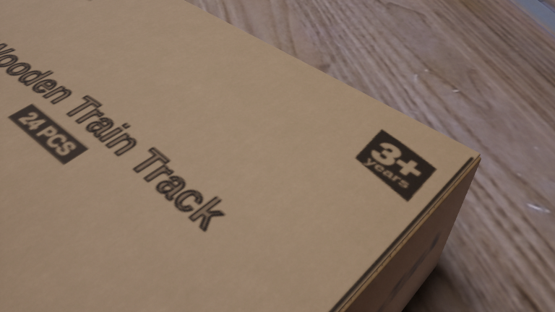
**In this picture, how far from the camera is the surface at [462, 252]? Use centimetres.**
21.3 centimetres

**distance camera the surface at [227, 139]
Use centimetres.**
16.3 centimetres

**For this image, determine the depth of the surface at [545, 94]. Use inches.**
11.1 inches

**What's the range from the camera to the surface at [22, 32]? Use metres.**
0.200 metres

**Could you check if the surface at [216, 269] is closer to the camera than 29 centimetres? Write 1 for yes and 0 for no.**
1

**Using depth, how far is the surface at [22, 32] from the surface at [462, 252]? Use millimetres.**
194 millimetres

